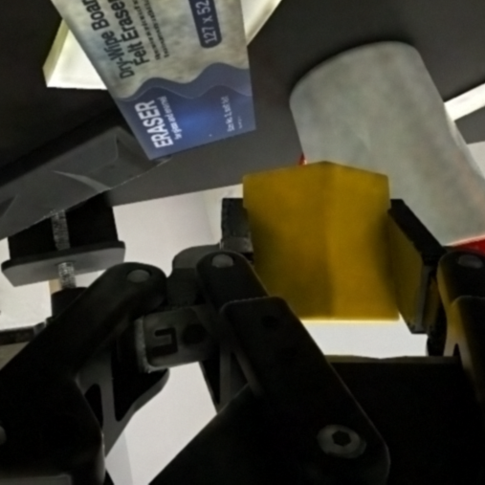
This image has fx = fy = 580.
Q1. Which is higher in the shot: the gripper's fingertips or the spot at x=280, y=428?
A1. The gripper's fingertips

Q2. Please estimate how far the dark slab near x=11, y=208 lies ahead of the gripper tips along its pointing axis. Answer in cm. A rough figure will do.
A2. 14

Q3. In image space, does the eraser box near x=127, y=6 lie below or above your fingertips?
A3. Above

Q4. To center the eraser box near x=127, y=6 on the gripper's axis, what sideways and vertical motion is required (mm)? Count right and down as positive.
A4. (-54, -62)

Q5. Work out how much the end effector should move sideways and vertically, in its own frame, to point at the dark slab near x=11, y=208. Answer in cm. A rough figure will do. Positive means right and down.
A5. (-14, 6)

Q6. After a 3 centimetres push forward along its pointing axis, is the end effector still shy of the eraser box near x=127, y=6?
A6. No

